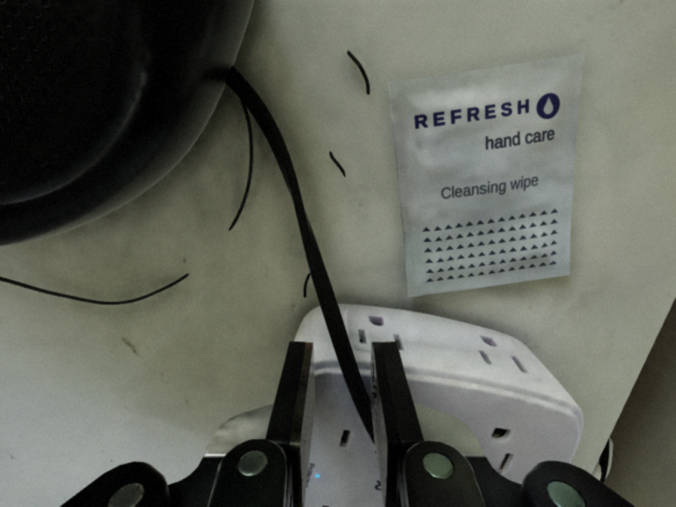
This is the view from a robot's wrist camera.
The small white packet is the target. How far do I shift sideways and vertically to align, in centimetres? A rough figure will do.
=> 6 centimeters right, 4 centimeters up
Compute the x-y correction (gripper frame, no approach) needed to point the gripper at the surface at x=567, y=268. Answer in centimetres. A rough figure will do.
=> 9 centimeters right, 2 centimeters up
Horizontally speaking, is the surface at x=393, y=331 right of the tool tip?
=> yes
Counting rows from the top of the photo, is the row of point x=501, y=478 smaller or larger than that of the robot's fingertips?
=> larger
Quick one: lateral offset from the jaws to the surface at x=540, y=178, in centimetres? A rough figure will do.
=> 7 centimeters right
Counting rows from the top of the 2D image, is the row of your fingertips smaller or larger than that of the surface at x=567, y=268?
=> larger
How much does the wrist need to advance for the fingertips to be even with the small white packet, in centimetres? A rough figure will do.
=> approximately 4 centimeters
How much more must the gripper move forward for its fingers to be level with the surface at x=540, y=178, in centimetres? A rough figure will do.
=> approximately 4 centimeters
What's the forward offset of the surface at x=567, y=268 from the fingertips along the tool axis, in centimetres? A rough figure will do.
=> approximately 4 centimeters
